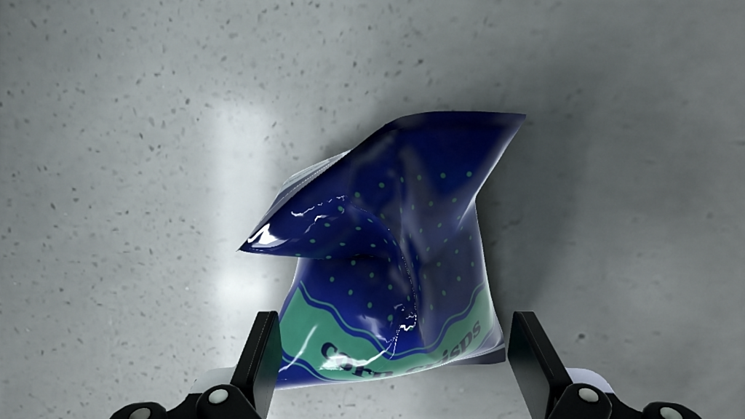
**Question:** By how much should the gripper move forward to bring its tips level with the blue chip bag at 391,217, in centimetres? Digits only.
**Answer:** 1.1

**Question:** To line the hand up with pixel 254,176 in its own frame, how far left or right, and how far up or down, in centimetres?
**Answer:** left by 7.1; up by 3.0

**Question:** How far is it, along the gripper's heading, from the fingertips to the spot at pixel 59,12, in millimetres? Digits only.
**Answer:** 98

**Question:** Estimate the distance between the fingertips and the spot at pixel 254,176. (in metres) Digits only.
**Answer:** 0.110

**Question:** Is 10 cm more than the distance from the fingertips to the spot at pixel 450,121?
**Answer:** yep

